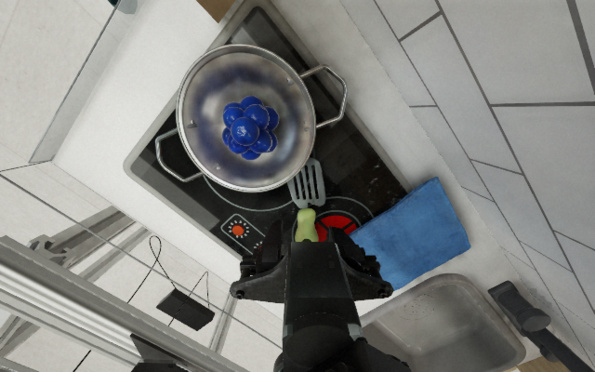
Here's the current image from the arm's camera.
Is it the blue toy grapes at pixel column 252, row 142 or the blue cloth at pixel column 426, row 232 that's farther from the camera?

the blue cloth

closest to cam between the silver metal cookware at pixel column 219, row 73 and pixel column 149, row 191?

the silver metal cookware at pixel column 219, row 73

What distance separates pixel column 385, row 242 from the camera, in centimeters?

20.0 cm

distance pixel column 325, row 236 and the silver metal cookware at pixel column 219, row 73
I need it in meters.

0.174 m

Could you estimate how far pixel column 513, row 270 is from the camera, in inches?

9.0 in

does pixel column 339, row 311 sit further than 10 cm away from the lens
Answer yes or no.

no

